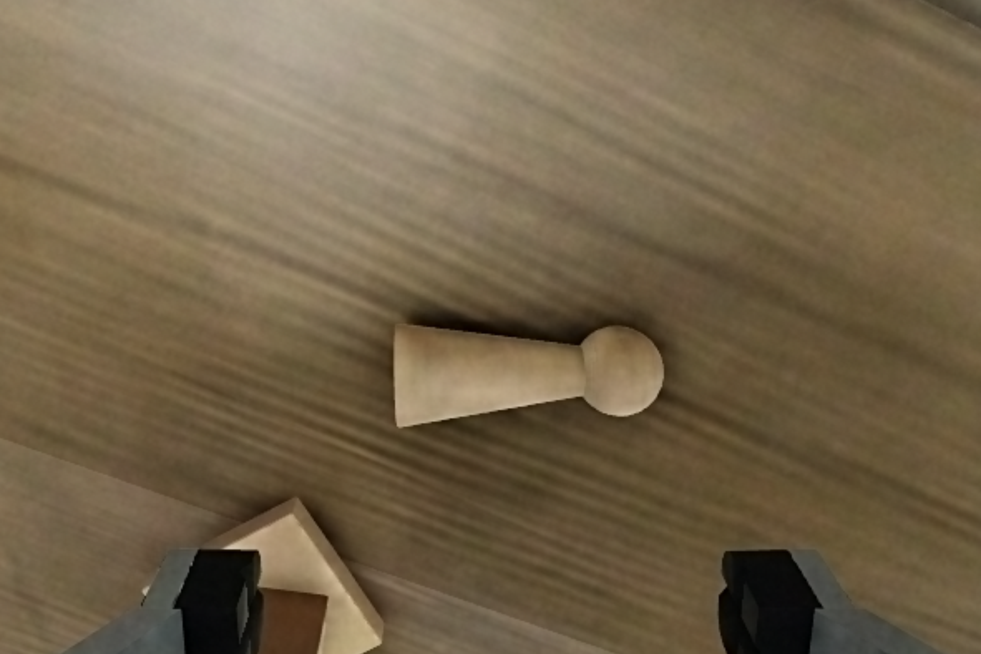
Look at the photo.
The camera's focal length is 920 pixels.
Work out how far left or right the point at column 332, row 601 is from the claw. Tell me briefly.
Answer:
Maybe 36 millimetres to the left.
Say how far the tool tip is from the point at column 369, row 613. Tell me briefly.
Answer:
95 millimetres in a straight line.
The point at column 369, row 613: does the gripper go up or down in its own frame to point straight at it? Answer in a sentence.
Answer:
For pointing at the point at column 369, row 613, the required vertical shift in the gripper's frame is down.
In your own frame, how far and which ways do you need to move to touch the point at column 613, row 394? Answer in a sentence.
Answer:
It's 29 millimetres to the right, 10 millimetres up and 51 millimetres forward.
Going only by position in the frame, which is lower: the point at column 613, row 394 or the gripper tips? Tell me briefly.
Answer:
The gripper tips are lower in the frame.
